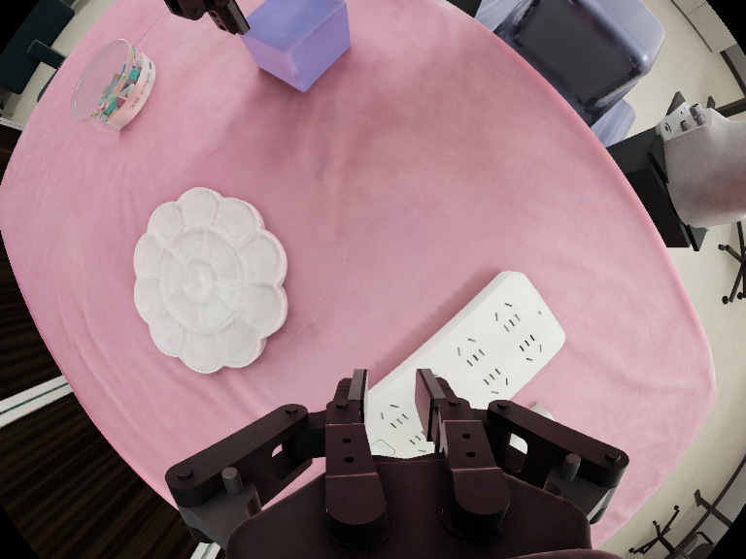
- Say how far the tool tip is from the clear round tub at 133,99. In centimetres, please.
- Distance is 39.3 cm.
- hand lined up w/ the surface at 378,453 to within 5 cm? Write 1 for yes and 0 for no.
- 0
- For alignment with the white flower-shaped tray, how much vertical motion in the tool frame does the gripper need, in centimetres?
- I'd say 4.3 cm up.
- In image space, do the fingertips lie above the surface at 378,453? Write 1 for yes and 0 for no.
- 1.
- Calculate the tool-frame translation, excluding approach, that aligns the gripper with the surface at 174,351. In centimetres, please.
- The gripper should go 20.8 cm left and 2.5 cm down.
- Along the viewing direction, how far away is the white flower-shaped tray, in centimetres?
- Around 24.6 cm.
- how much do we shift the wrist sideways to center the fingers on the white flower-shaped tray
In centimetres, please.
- 17.0 cm left, approximately.
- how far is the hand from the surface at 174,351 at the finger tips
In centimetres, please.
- About 23.3 cm straight-line.
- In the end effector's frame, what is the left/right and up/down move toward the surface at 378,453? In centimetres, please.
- To center the surface at 378,453 on the tool axis, the gripper moves 0.5 cm left and 10.7 cm down.
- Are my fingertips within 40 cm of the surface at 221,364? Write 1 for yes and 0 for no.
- 1
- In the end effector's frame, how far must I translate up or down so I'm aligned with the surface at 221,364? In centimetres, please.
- For the arm to point straight at the surface at 221,364, its up/down shift in the tool frame is 3.1 cm down.
